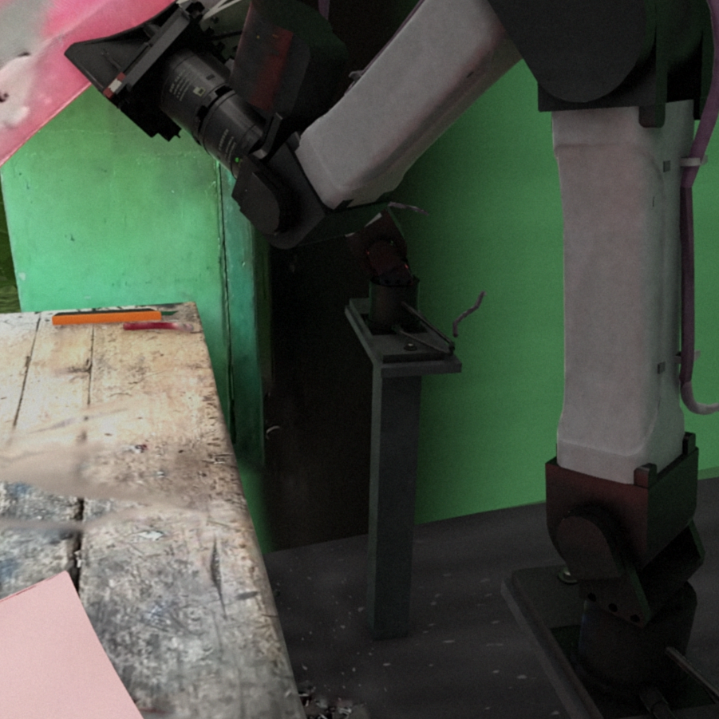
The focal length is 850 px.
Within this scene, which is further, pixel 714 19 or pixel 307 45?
pixel 307 45

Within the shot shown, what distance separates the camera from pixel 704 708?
1.621 ft

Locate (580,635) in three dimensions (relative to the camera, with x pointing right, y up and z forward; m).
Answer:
(0.137, -0.170, 0.525)

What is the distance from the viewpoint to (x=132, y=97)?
0.637 m

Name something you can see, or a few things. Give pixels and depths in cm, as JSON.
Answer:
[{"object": "orange black flat bar", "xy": [141, 313], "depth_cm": 110.3}]

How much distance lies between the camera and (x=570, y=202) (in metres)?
0.441

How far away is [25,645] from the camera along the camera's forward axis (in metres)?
0.504

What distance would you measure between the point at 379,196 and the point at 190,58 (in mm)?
184

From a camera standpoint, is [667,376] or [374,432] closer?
[667,376]

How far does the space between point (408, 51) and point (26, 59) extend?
1.219 ft

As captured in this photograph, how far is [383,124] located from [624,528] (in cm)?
27.3

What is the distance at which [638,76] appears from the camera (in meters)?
0.393

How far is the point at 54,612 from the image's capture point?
0.522 m

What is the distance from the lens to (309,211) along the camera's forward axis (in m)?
0.566

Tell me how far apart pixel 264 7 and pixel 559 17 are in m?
0.239

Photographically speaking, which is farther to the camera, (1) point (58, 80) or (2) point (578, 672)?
(1) point (58, 80)

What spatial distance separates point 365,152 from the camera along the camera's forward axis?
532 mm

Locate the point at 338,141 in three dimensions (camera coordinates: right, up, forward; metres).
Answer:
(-0.013, 0.137, 0.541)
